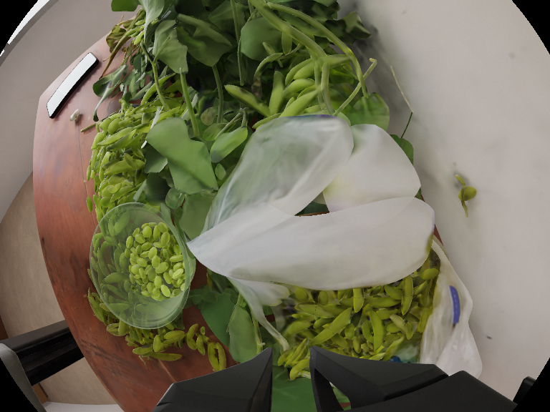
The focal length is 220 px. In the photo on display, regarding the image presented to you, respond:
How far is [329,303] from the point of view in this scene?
180mm

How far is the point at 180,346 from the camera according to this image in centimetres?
20.5

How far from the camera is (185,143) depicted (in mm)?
155

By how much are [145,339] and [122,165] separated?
20.9 centimetres

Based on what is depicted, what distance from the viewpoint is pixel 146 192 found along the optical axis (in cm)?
19.0

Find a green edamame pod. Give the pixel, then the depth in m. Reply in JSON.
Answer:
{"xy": [344, 317], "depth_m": 0.173}

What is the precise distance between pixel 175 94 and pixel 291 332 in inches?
12.51

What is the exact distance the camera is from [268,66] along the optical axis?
21.4 cm

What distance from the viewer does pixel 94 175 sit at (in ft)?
0.698

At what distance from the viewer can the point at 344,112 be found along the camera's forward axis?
0.532 feet

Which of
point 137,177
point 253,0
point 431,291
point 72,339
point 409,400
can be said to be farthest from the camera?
point 72,339

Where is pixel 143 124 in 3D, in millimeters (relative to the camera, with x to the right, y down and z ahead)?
(-151, -93, 205)

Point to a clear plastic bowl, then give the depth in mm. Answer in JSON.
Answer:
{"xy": [118, 287], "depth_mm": 173}

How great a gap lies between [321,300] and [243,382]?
152mm

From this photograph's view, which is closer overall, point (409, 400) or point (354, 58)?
point (409, 400)

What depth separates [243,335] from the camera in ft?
0.586

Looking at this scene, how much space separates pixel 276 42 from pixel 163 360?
36.8cm

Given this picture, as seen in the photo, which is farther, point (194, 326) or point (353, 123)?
point (194, 326)

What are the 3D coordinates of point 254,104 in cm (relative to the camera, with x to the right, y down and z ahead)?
(-1.7, -8.5, 16.8)
